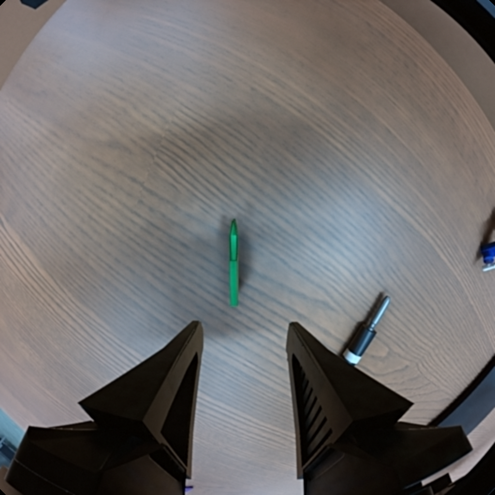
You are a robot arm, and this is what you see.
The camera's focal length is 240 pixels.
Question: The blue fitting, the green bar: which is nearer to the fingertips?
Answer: green bar

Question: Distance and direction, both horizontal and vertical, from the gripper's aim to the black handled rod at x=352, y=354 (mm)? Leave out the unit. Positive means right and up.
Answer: 78, -61

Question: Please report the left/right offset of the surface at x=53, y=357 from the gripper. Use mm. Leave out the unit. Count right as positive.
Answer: -190

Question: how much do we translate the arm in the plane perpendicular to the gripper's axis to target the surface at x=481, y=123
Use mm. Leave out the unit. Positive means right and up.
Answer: 231, 130

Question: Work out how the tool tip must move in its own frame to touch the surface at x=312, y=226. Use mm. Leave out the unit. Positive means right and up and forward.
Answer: 42, 24, 64

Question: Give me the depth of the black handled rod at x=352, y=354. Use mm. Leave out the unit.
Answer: 150

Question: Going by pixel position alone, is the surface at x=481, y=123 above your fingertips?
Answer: yes

